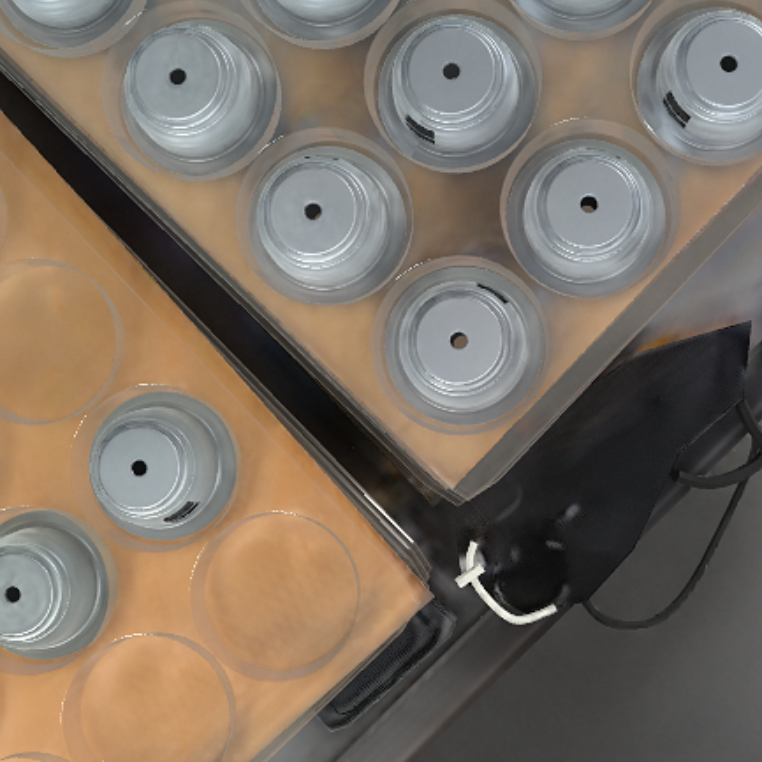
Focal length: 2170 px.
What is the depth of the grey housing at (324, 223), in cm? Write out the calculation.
True size: about 9.1 cm
Edge pixels: (257, 190), (397, 260)
Size in pixels = sqrt((397 - 257)^2 + (260 - 190)^2) = 157 px
Distance = focal length * true size / size in pixels = 2170 * 9.1 / 157 = 125.8 cm
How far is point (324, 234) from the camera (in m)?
1.178
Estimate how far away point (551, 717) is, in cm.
235.4
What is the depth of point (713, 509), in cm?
235.7
